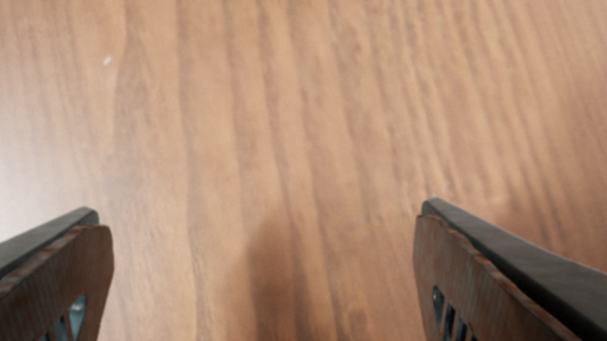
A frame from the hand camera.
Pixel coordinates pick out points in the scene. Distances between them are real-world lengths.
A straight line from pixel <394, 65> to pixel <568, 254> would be 0.073 meters long.
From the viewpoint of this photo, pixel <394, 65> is 0.168 meters away.
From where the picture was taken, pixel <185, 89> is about 0.158 meters away.
